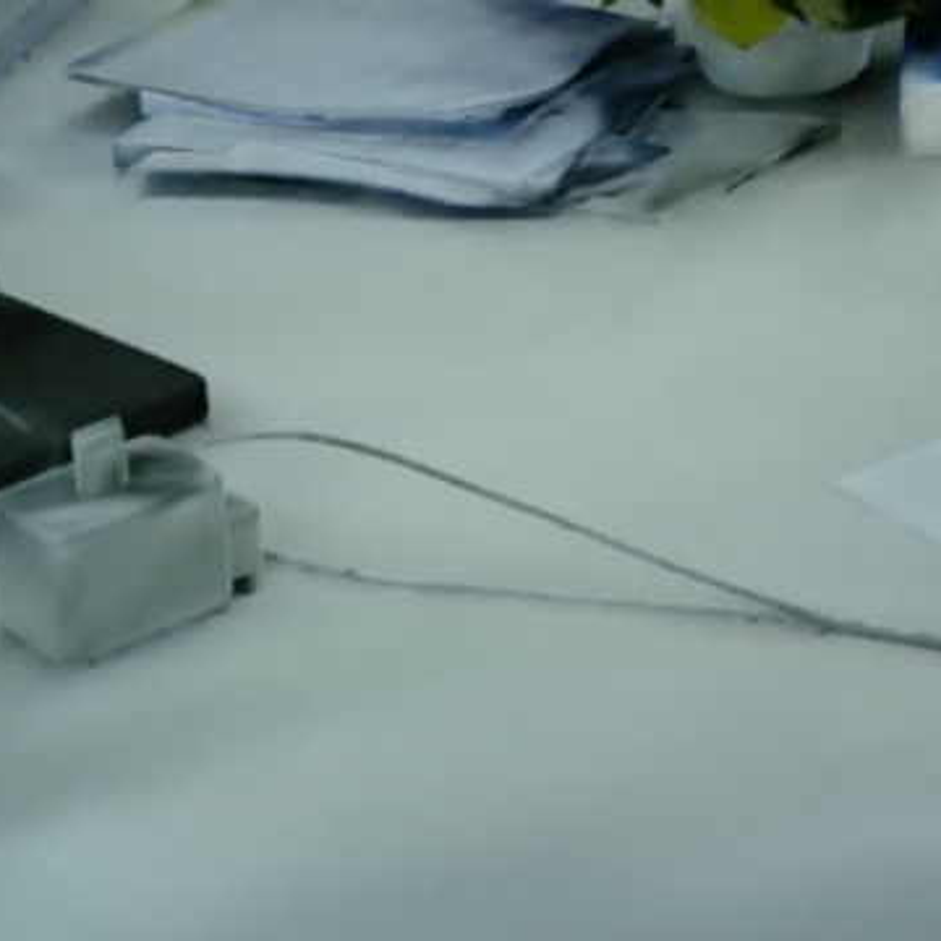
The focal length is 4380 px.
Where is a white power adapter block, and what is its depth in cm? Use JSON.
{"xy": [113, 555], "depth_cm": 201.0}
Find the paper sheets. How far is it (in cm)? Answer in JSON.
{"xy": [597, 95], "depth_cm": 259.2}
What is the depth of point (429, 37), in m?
2.66
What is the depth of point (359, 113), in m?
2.55
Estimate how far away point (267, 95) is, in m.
2.59
